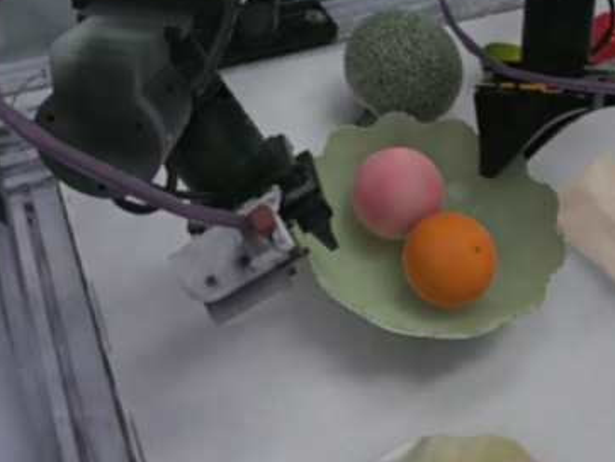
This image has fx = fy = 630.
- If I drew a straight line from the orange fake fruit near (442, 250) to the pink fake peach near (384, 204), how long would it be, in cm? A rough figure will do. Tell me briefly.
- Roughly 6 cm in a straight line.
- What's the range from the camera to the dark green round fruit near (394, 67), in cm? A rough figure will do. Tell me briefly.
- I'd say 57 cm.
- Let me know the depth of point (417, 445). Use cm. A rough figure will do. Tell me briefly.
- 39 cm.
